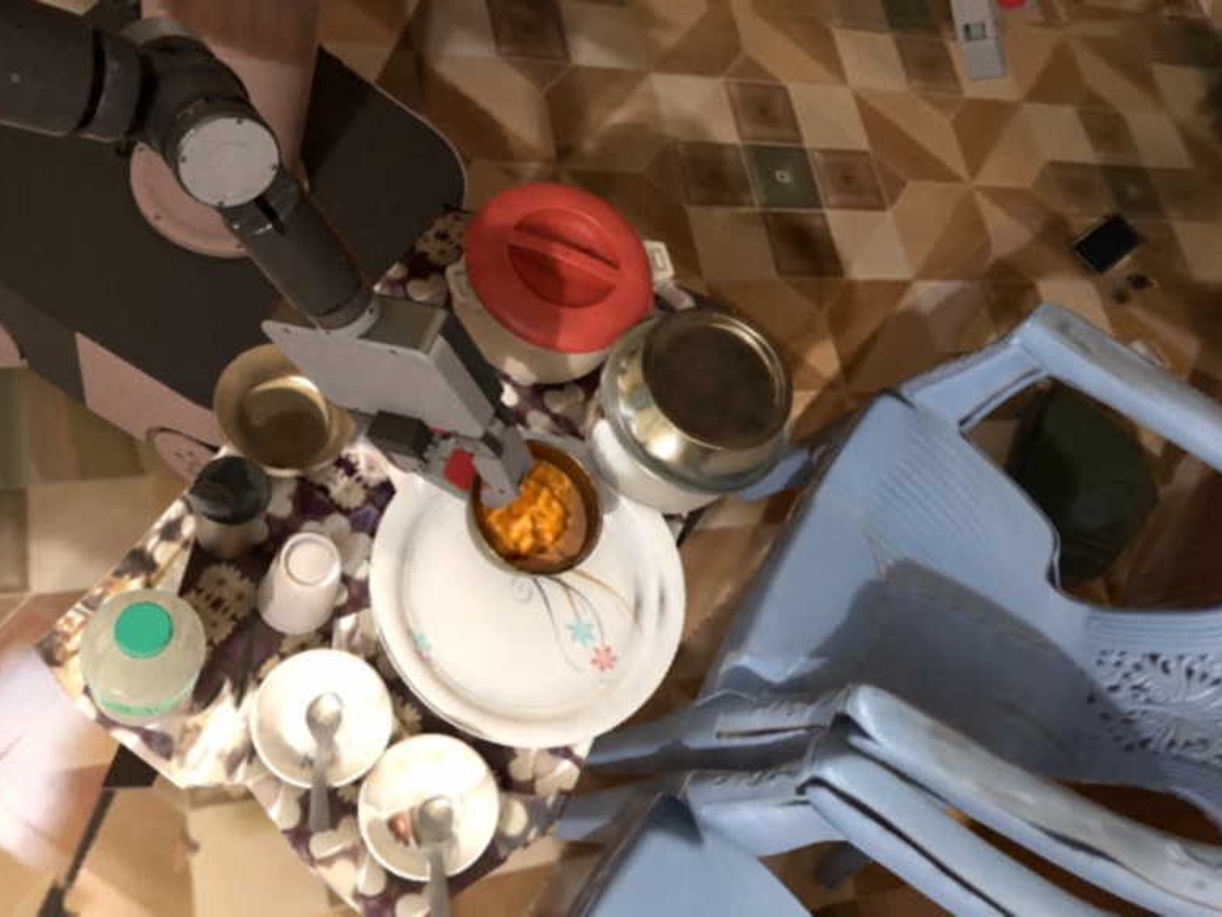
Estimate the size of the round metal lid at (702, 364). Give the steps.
Real span ≈ 15.1 cm
Opposite edges: (658, 320), (774, 436)
Span in pixels = √((774 - 658)² + (436 - 320)²) = 164 px
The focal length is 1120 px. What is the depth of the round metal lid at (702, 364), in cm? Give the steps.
Depth = focal length · real span / span in pixels = 1120 · 15.1 / 164 = 103.1 cm
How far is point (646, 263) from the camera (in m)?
1.120
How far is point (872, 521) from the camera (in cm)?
124.6
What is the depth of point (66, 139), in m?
1.240
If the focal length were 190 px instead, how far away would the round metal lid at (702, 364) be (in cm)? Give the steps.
Depth = focal length · real span / span in pixels = 190 · 15.1 / 164 = 17.5 cm
